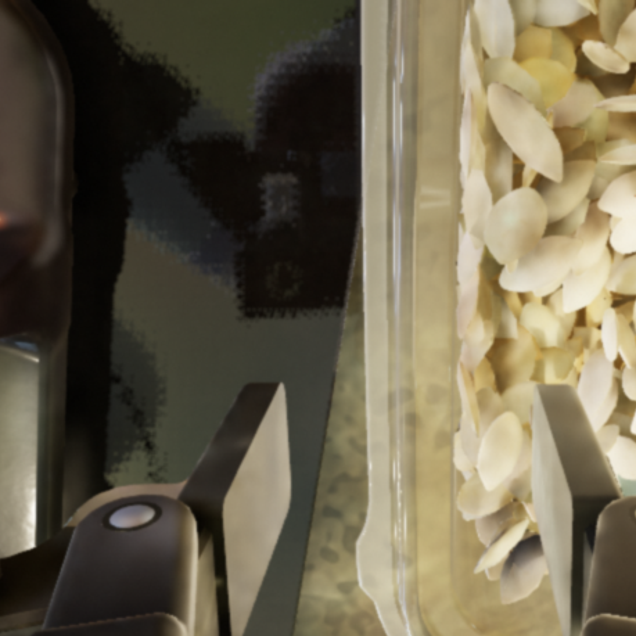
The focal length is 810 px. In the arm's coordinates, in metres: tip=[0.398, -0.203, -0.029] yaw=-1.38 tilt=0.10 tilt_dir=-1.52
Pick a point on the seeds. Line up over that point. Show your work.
Seeds: pixel (500, 245)
Going straight down, the gripper lands at: (404, 397)
Error right in the image: about 0.019 m
Error up in the image: about 0.022 m
Image right, in the arm's axes = (cos(yaw), sin(yaw)) = (cos(-1.38), sin(-1.38)) = (0.190, -0.982)
Image up, in the arm's axes = (-sin(yaw), cos(yaw)) = (0.982, 0.190)
Move = error right * image right + error up * image up = 0.019 * (0.190, -0.982) + 0.022 * (0.982, 0.190) = (0.025, -0.014) m
New position = tip + move = (0.398, -0.203) + (0.025, -0.014) = (0.423, -0.217) m
Distance to move = sqrt(0.025^2 + (-0.014)^2) = 0.029 m
Lined up before moving (within 0.02 m)? 0.029 >= 0.02, so no
